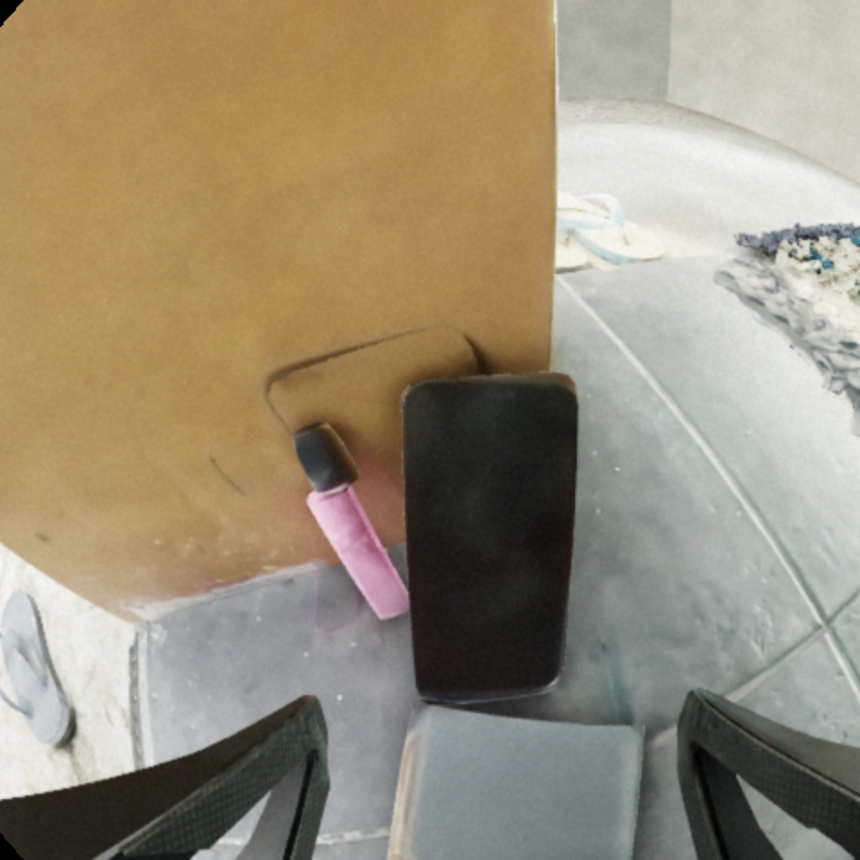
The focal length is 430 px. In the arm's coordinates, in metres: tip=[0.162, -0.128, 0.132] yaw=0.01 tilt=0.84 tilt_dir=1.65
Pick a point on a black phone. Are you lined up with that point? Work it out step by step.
Black phone: pixel (455, 500)
Spot straight below the gripper: (510, 730)
Error right in the image ≈ -0.017 m
Error up in the image ≈ 0.083 m
Image right, in the arm's axes = (cos(yaw), sin(yaw)) = (cos(0.01), sin(0.01)) = (1.000, 0.010)
Image up, in the arm's axes = (-sin(yaw), cos(yaw)) = (-0.010, 1.000)
Move = error right · image right + error up · image up = -0.017 · (1.000, 0.010) + 0.083 · (-0.010, 1.000) = (-0.018, 0.083) m
Target = tip + move = (0.162, -0.128) + (-0.018, 0.083) = (0.144, -0.045) m
Distance to move = √((-0.018)² + 0.083²) = 0.085 m
Lined up (within 0.02 m)? 0.085 ≥ 0.02, so no
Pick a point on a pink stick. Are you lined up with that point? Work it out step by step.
Pink stick: pixel (321, 439)
Spot straight below the gripper: (510, 730)
Error right in the image ≈ -0.066 m
Error up in the image ≈ 0.097 m
Image right, in the arm's axes = (cos(yaw), sin(yaw)) = (cos(0.01), sin(0.01)) = (1.000, 0.010)
Image up, in the arm's axes = (-sin(yaw), cos(yaw)) = (-0.010, 1.000)
Move = error right · image right + error up · image up = -0.066 · (1.000, 0.010) + 0.097 · (-0.010, 1.000) = (-0.067, 0.096) m
Target = tip + move = (0.162, -0.128) + (-0.067, 0.096) = (0.095, -0.032) m
Distance to move = √((-0.067)² + 0.096²) = 0.117 m
Lined up (within 0.02 m)? 0.117 ≥ 0.02, so no
